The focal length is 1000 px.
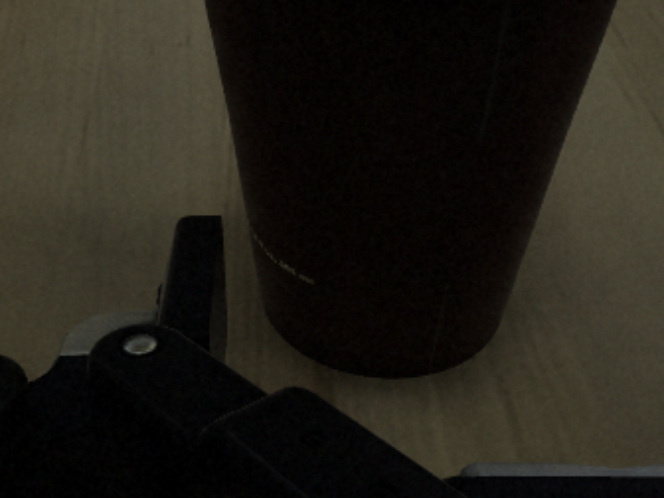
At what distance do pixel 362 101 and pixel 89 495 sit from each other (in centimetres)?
8.3

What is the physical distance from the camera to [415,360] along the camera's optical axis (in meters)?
0.225

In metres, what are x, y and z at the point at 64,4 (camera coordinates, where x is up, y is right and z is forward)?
(0.090, -0.099, 0.358)

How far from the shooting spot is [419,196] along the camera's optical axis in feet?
0.609

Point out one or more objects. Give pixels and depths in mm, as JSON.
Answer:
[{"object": "brown paper cup", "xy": [439, 42], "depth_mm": 159}]

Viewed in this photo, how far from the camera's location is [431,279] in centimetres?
20.4

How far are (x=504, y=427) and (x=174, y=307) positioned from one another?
11.3cm

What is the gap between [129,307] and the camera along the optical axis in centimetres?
24.4

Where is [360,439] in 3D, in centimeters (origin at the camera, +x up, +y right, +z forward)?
(-1.7, 0.3, 9.3)

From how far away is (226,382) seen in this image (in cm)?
10.8

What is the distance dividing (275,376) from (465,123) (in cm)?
8.4

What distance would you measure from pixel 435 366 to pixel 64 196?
4.56 inches

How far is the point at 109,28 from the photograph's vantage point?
34.6 cm

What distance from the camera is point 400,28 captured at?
157 millimetres

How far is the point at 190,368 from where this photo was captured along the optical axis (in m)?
0.111

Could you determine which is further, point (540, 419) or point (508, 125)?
point (540, 419)

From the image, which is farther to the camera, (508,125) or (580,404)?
(580,404)
